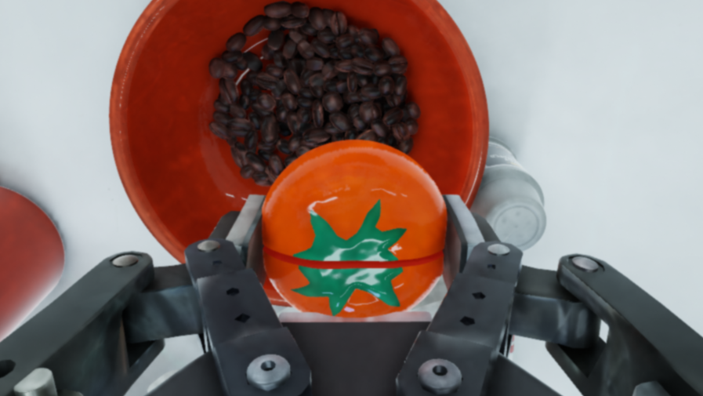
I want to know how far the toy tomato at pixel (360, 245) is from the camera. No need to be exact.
14 cm
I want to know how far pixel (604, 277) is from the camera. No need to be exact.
11 cm
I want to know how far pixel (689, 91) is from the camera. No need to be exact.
27 cm
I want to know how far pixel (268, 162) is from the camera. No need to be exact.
28 cm
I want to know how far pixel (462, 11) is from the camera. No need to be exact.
25 cm
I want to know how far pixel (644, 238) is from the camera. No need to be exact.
30 cm
